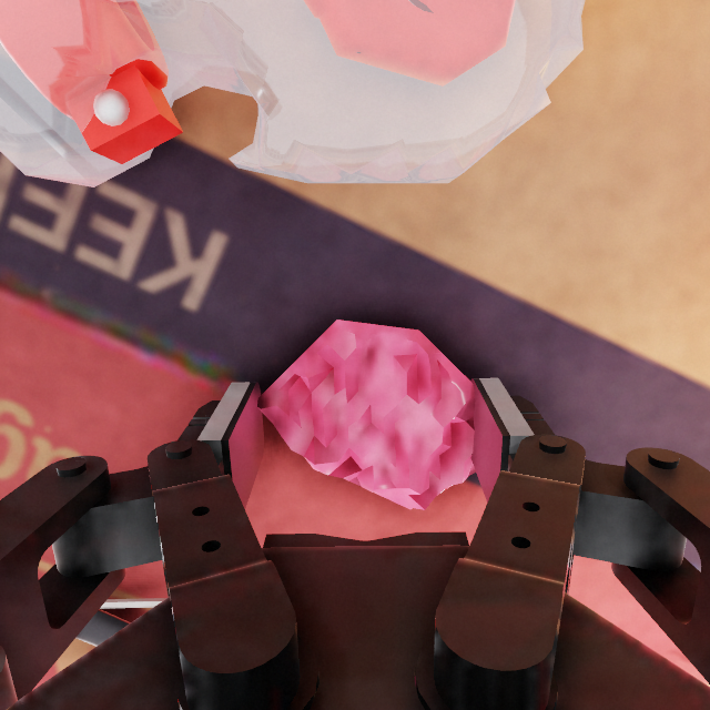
* **camera range gap the pink scrap seen at (365, 419) over the red bicycle component seen at (139, 109):** 1.6 inches.
* **camera range to pixel (150, 123):** 4.4 inches.
* **estimated depth of pixel (450, 435):** 6.2 inches.
